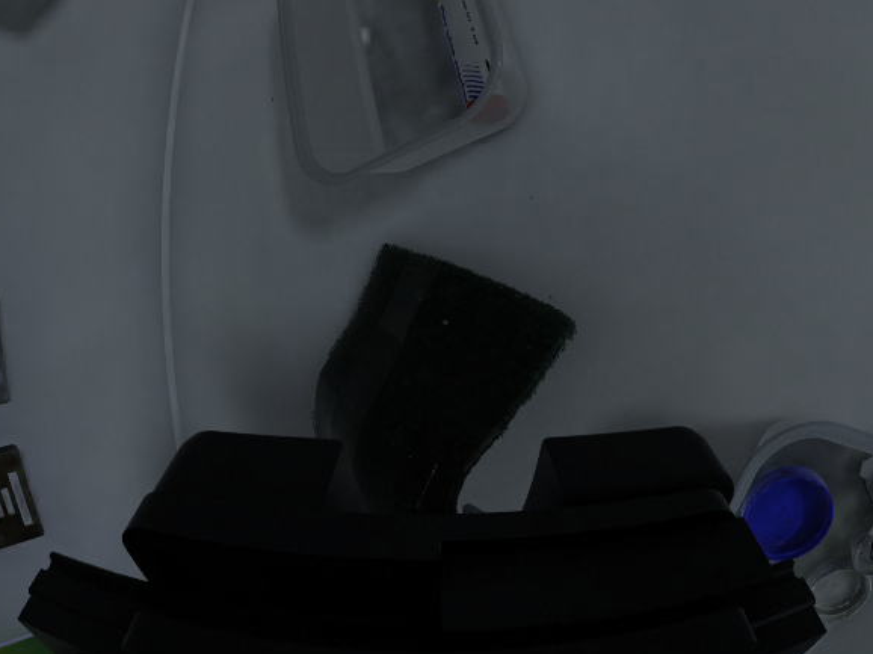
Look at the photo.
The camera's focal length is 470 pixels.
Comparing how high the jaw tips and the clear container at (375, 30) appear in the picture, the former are lower.
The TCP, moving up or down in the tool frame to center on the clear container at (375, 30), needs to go 17.1 cm up.
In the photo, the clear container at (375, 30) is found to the left of the gripper.
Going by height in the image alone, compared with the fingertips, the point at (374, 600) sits lower.
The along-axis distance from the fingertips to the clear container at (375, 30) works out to 17.3 cm.
